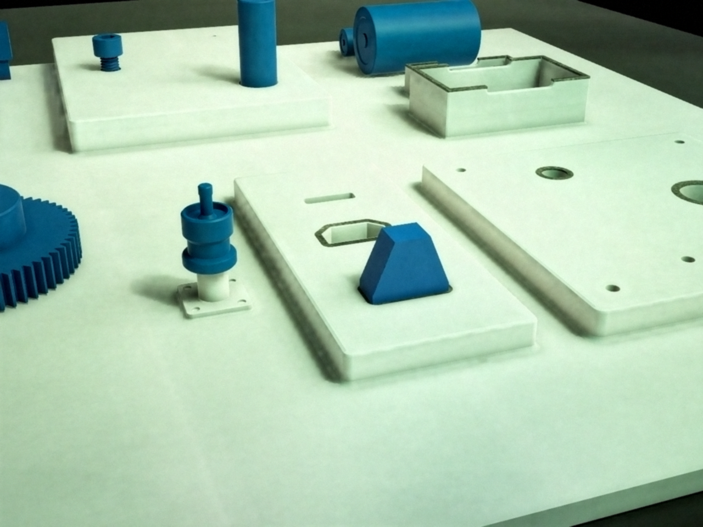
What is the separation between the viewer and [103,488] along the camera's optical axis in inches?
6.80

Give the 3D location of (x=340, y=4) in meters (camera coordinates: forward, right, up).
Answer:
(0.653, -0.008, 0.192)

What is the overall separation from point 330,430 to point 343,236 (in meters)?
0.087

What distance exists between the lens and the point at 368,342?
20.5 cm

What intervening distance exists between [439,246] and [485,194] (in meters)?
0.043

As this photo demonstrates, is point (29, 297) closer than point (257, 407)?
No

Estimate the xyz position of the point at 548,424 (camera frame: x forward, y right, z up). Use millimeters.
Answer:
(192, 43, -35)

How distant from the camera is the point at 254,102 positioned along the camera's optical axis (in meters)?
0.358

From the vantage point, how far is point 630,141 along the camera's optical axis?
1.088 feet

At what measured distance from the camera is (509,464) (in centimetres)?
18.0

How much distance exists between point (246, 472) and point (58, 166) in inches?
7.66

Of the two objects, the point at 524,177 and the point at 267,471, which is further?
the point at 524,177

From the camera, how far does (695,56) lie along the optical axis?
51.4 cm

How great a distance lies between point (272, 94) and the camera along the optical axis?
14.49 inches

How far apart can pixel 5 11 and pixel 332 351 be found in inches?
20.42

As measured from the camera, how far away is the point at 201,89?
374mm

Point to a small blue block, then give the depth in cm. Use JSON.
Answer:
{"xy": [401, 267], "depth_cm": 21.9}

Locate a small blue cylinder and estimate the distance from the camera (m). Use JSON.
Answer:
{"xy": [258, 34], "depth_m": 0.368}

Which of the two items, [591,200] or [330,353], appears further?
[591,200]
